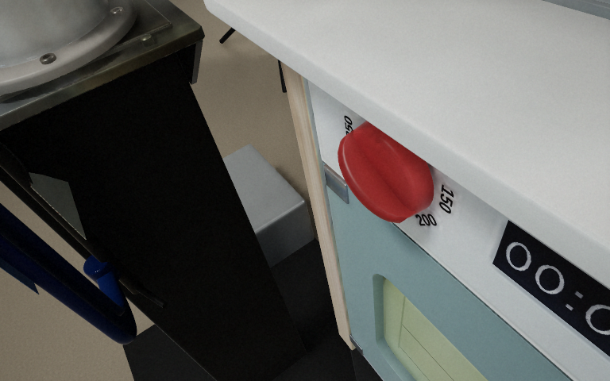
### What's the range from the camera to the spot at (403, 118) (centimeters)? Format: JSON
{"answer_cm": 9.0}

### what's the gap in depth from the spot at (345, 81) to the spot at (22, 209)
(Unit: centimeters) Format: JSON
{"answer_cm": 120.0}

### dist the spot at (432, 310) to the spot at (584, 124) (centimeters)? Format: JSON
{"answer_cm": 13.2}

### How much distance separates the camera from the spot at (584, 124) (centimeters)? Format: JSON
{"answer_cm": 8.0}

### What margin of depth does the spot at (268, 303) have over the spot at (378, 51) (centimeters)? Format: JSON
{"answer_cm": 51.7}

